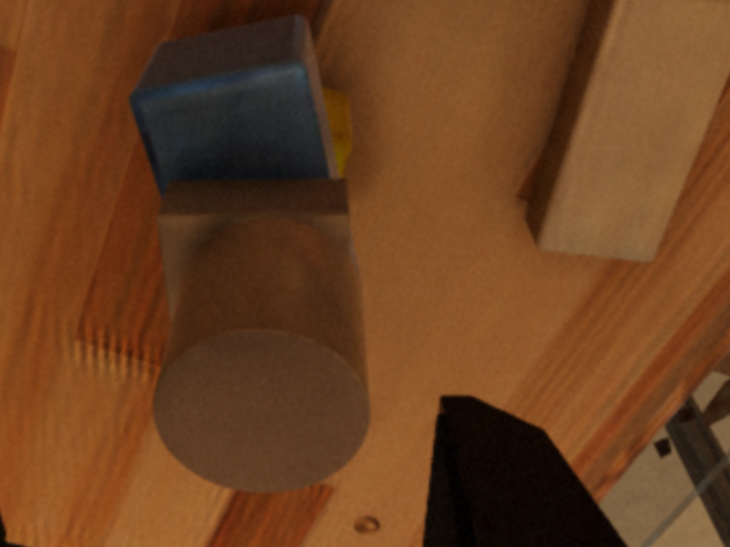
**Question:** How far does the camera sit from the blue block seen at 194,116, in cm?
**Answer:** 13.6 centimeters.

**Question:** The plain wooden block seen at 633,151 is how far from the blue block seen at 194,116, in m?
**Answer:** 0.102 meters.

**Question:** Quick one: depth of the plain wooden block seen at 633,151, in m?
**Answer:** 0.190 meters.

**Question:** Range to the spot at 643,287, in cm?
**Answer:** 23.0 centimeters.

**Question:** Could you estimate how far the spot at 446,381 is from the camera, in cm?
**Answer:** 24.4 centimeters.

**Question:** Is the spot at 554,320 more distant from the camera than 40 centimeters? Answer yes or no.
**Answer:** No.

